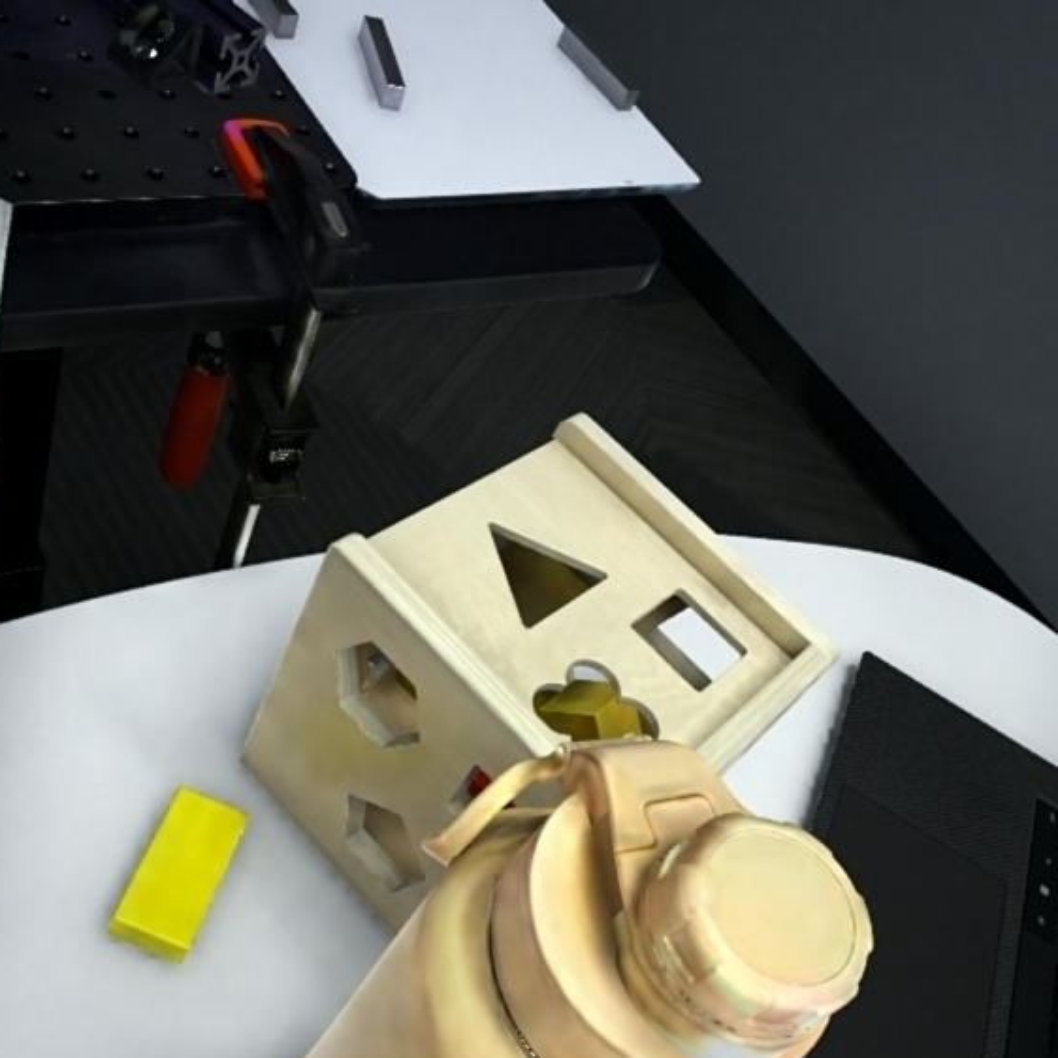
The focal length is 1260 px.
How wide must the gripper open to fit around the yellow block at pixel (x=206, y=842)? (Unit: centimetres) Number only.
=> 2.9
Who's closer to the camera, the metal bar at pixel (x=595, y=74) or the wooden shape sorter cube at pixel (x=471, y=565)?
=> wooden shape sorter cube
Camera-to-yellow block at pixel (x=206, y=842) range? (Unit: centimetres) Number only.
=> 47.1
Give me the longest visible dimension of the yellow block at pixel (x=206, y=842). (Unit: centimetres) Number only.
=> 6.1
